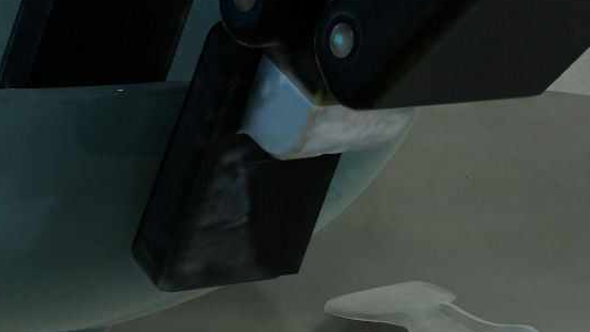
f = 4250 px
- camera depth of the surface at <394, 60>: 47.0 centimetres
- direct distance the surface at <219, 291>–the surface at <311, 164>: 11.9 centimetres
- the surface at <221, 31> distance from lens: 50.3 centimetres
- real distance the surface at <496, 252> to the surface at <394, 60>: 17.2 centimetres
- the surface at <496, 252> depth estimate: 63.9 centimetres
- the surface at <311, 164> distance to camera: 51.8 centimetres
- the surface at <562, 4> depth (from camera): 46.9 centimetres
